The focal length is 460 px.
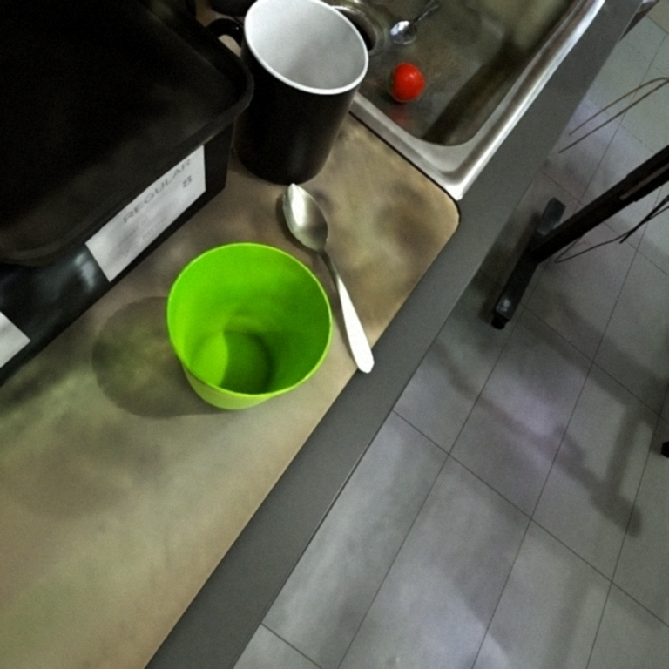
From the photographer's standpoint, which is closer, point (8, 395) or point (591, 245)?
point (8, 395)

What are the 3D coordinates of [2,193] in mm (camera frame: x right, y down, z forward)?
(-155, -66, 215)

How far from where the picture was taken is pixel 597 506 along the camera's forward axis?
1.393 m

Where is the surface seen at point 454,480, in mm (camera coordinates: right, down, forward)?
(332, 405, 1278)

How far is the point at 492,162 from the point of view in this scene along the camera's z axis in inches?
18.69

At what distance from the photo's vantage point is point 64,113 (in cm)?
23.6

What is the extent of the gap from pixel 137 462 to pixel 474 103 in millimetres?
675

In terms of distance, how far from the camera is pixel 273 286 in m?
0.271

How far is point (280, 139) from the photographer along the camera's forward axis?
32.7cm

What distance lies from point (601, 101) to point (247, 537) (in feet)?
8.257

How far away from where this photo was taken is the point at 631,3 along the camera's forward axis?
68.0 centimetres

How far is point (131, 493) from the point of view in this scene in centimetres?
27.5

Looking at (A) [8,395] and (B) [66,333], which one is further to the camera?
(B) [66,333]

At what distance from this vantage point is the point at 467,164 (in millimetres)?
460

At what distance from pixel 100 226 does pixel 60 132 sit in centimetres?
4.8

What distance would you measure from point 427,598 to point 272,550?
104.1 centimetres

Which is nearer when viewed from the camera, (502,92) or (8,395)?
(8,395)

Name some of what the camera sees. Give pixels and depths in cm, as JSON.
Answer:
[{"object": "spoon", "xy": [402, 34], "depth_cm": 69.5}, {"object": "green cup", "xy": [247, 325], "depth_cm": 32.1}, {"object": "red fruit", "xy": [406, 83], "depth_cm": 61.2}]
